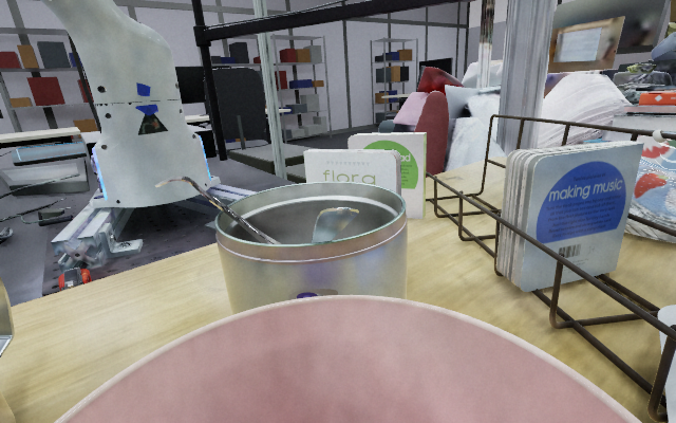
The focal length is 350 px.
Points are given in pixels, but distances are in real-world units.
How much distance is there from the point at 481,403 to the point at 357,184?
170mm

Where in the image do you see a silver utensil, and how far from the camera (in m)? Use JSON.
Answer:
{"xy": [238, 220], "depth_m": 0.208}

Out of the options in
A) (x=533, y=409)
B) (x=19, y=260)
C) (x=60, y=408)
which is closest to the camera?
(x=533, y=409)

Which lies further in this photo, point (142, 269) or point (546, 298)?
point (142, 269)

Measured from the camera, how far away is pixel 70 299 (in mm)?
295

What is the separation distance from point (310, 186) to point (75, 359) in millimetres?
192

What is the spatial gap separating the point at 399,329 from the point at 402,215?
86 millimetres

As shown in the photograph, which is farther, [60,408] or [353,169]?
[353,169]

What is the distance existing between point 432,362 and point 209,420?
0.07 meters

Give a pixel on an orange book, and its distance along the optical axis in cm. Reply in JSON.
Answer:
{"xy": [663, 98], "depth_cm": 64.3}

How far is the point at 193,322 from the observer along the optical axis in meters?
0.25

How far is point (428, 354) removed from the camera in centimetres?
11.1

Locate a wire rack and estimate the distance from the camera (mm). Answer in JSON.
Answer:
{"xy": [609, 354], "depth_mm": 192}

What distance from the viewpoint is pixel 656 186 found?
30.7 cm

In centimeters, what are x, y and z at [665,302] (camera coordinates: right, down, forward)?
(22.5, 6.3, 23.8)

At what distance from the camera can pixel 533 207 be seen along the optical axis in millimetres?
230

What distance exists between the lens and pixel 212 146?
115.7cm

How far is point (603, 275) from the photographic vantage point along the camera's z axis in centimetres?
26.6

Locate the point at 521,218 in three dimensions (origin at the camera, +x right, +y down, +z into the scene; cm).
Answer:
(12.6, 0.5, 23.9)

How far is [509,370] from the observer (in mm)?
94
